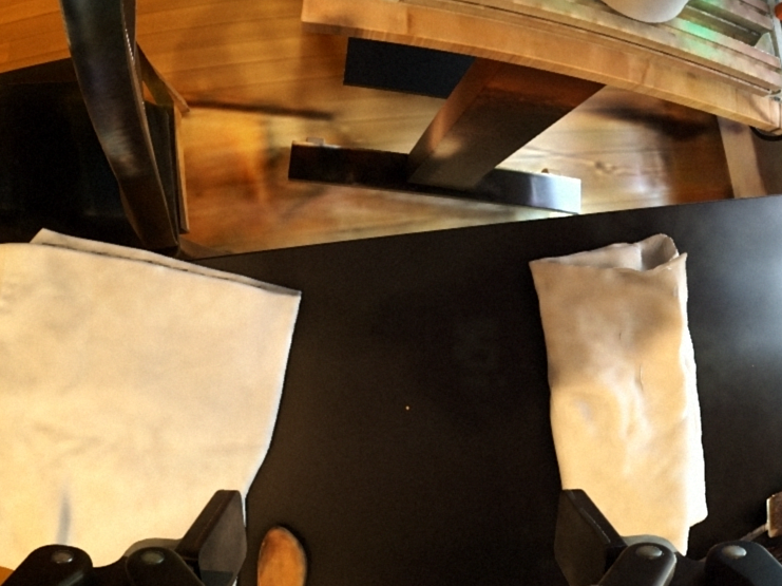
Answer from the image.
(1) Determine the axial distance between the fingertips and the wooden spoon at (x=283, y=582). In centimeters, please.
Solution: 22.5cm.
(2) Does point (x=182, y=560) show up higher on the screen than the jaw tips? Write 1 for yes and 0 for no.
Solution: 0.
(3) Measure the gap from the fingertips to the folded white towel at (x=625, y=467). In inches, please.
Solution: My estimate: 11.9in.
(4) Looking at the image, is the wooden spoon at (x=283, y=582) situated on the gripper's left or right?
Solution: My answer: left.
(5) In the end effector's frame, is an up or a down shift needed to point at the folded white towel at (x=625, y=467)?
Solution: The gripper should go down.
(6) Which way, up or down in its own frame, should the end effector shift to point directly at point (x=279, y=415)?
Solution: It's down.
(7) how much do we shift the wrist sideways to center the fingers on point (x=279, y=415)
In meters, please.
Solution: I'd say 0.084m left.
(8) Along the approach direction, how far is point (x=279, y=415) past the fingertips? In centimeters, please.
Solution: Approximately 24.8cm.
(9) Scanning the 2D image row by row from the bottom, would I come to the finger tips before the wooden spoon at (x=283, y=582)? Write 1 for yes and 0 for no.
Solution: 0.
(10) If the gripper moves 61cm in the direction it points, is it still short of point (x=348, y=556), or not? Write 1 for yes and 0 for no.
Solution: 0
